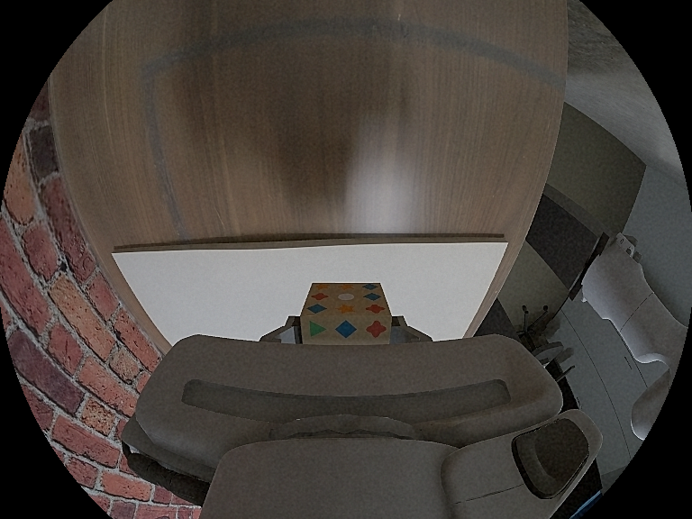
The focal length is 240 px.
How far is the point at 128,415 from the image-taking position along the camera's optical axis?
0.953 ft

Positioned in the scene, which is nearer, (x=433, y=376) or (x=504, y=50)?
(x=433, y=376)

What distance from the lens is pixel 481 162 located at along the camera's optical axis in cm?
22.1

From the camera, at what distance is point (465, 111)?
0.618 feet

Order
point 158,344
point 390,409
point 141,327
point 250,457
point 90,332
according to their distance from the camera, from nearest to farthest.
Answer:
1. point 250,457
2. point 390,409
3. point 90,332
4. point 141,327
5. point 158,344

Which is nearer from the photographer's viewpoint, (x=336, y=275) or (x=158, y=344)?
(x=336, y=275)

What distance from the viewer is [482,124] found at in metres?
0.195

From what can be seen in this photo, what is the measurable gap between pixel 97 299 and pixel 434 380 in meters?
0.552

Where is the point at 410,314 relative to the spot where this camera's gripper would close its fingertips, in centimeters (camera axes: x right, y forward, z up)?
(9.7, 17.4, -3.4)

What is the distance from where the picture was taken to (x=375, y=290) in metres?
0.172

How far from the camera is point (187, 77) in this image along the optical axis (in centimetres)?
15.4

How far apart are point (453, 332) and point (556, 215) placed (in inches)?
14.82

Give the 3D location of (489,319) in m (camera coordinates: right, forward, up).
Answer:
(0.530, 0.760, -0.221)

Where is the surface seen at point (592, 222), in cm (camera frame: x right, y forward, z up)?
(56.5, 33.8, 8.6)

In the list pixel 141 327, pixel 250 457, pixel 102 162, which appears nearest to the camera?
pixel 250 457

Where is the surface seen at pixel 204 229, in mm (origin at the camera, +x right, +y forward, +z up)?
(-178, 265, 38)

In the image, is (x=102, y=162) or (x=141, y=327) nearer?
(x=102, y=162)

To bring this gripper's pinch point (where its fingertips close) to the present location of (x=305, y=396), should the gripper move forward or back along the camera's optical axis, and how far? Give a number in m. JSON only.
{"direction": "back", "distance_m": 0.088}

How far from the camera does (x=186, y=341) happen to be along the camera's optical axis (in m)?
0.111

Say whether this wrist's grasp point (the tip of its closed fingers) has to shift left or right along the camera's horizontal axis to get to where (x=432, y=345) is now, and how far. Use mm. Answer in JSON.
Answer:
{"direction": "right", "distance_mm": 45}

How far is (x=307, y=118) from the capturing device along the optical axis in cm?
19.7

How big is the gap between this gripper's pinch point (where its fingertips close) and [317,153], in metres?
0.160

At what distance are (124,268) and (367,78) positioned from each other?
17.56 inches

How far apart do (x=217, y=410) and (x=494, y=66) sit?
0.335m

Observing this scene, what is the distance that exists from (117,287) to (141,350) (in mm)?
169

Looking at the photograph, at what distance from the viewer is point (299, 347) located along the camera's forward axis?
117 millimetres

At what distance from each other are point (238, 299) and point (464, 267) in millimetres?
319
